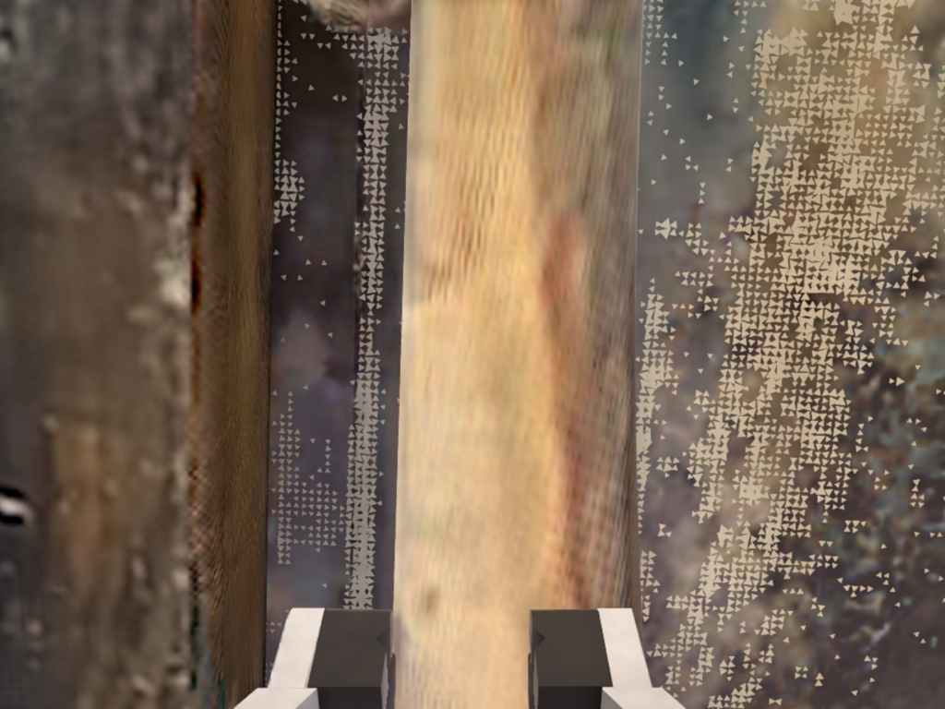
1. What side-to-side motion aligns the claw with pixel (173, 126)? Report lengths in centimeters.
6 centimeters left.
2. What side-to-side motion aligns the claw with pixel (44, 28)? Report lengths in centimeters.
9 centimeters left.
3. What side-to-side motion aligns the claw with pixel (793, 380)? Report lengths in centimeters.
9 centimeters right.
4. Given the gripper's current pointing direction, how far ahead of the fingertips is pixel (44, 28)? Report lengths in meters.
0.10 meters.
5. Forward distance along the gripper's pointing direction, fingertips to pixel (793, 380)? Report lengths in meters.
0.12 meters.
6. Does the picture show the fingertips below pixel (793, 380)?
Yes.
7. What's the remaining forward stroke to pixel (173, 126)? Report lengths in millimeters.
89 millimeters.
